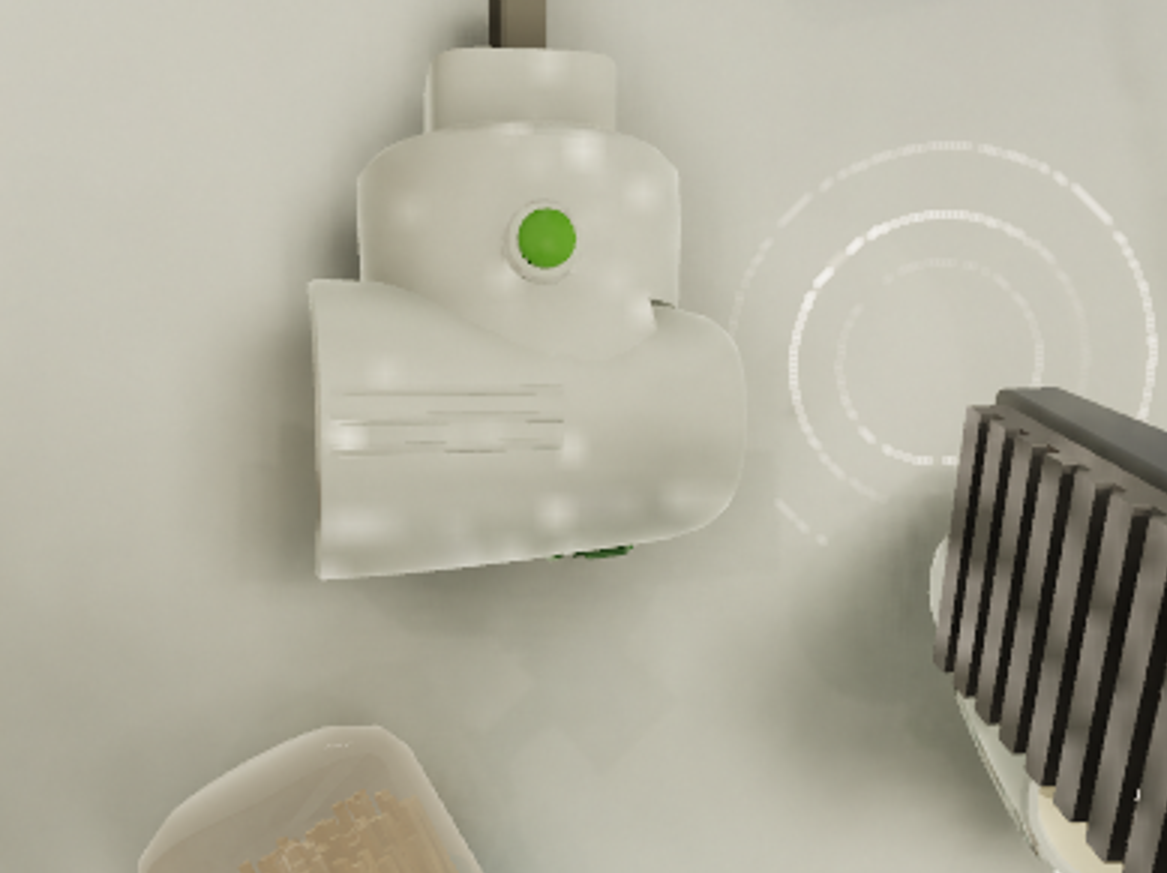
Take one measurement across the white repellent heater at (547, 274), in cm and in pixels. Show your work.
Actual size ≈ 4.4 cm
Edge pixels: (312, 280), (677, 271)
Size in the image = √((677 - 312)² + (280 - 271)²) = 365 px
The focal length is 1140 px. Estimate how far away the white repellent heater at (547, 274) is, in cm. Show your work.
Distance = focal length · actual size / size in the image = 1140 · 4.4 / 365 = 13.7 cm
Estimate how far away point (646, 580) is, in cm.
17.7
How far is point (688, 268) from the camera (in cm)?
17.1
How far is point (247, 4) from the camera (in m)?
0.169
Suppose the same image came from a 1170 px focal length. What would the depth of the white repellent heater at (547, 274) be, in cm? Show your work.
Distance = focal length · actual size / size in the image = 1170 · 4.4 / 365 = 14.1 cm
